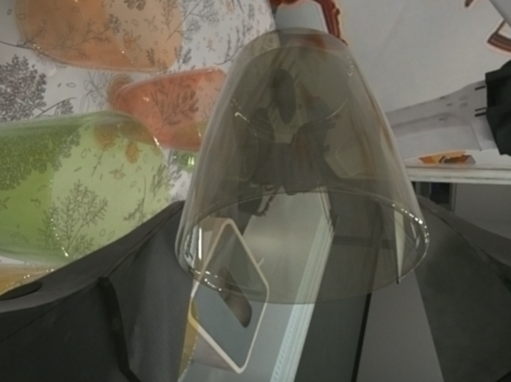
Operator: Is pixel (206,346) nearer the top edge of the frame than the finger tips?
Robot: No
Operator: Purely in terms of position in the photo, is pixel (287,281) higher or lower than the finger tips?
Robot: Lower
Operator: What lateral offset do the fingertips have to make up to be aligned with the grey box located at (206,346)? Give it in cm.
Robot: Left: 9.9 centimetres
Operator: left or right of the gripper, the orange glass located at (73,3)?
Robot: Left
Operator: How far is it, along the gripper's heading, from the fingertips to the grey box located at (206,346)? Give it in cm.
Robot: 5.1 centimetres
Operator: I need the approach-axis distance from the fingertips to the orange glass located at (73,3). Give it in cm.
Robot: 17.8 centimetres
